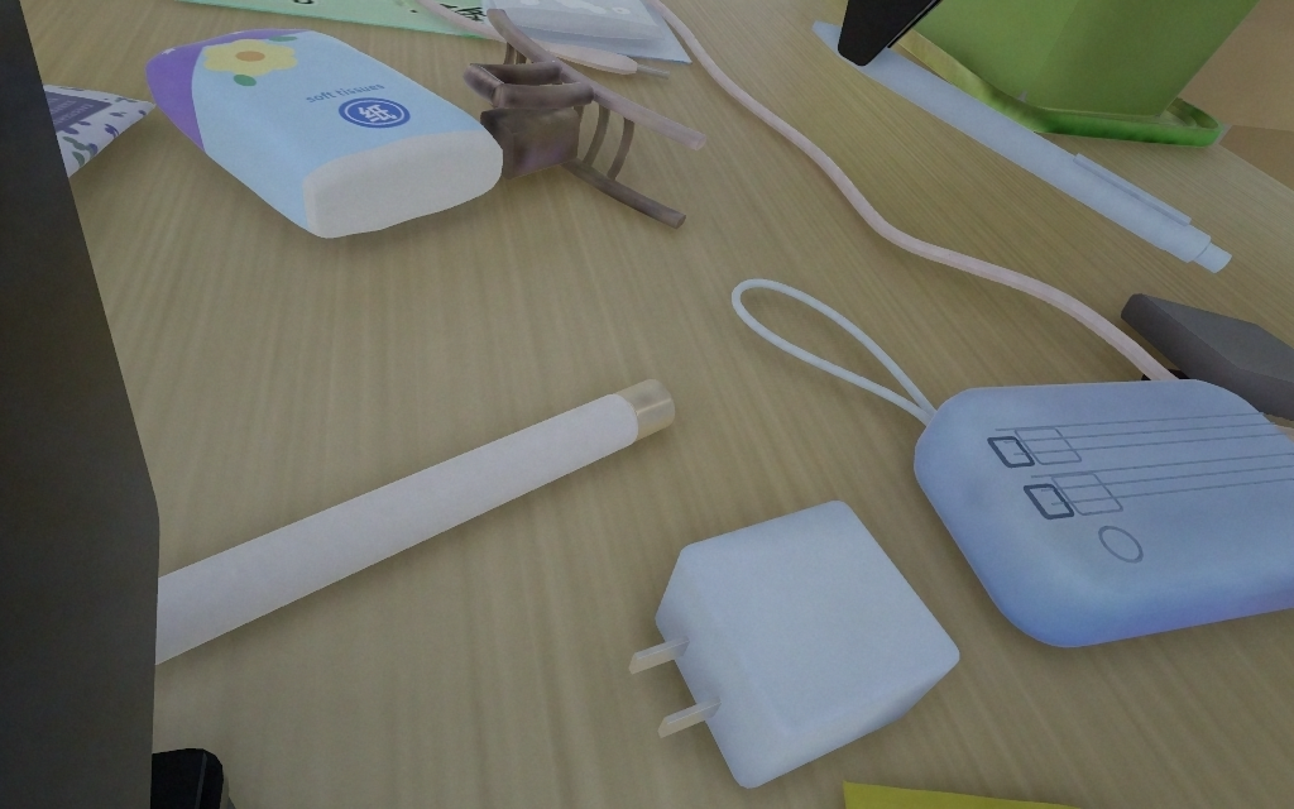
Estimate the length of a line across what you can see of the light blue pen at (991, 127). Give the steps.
Real size: about 14.7 cm
Endpoints: (813, 24), (1226, 263)
Size in pixels = sqrt((1226 - 813)^2 + (263 - 24)^2) = 477 px
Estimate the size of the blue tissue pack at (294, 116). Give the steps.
Real size: about 10.0 cm
Endpoints: (176, 46), (448, 208)
Size in pixels = sqrt((448 - 176)^2 + (208 - 46)^2) = 317 px
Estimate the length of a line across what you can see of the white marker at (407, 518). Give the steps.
Real size: about 1.4 cm
Endpoints: (391, 482), (419, 542)
Size in pixels = sqrt((419 - 391)^2 + (542 - 482)^2) = 66 px
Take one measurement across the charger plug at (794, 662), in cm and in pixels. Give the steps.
Real size: about 4.4 cm
Endpoints: (732, 532), (836, 749)
Size in pixels = sqrt((836 - 732)^2 + (749 - 532)^2) = 241 px
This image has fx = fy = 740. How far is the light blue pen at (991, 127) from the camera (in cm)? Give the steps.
Distance from the camera = focal length * real size / size in pixels = 740 * 14.7 / 477 = 22.8 cm
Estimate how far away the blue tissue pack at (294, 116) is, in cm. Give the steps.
Distance from the camera = focal length * real size / size in pixels = 740 * 10.0 / 317 = 23.3 cm
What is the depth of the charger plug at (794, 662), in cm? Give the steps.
Distance from the camera = focal length * real size / size in pixels = 740 * 4.4 / 241 = 13.5 cm
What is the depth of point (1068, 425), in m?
0.189
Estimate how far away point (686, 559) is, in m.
0.138
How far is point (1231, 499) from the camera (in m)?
0.181
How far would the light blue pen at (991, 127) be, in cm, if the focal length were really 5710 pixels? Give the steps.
Distance from the camera = focal length * real size / size in pixels = 5710 * 14.7 / 477 = 176.0 cm
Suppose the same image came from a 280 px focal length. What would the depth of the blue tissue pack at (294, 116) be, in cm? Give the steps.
Distance from the camera = focal length * real size / size in pixels = 280 * 10.0 / 317 = 8.8 cm
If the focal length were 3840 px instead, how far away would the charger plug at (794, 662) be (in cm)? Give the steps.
Distance from the camera = focal length * real size / size in pixels = 3840 * 4.4 / 241 = 70.1 cm
